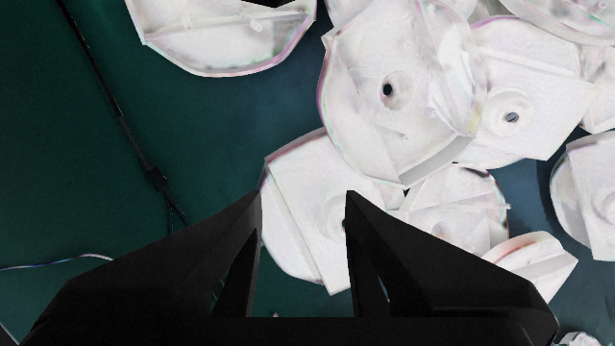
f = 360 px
Operator: Is the gap between the camera and the spot at x=293, y=111 smaller than 50 cm?
A. No B. Yes
Robot: B
Operator: From the camera, how far is the black cord at pixel x=151, y=175?
A. 15.7 cm B. 24.0 cm
Robot: B
Operator: Let me know the depth of the spot at x=224, y=18.
A. 14.7 cm B. 9.5 cm C. 22.7 cm
Robot: C
Operator: I want to know how far the spot at x=60, y=140 is from the camera.
A. 23.0 cm B. 49.7 cm
Robot: A
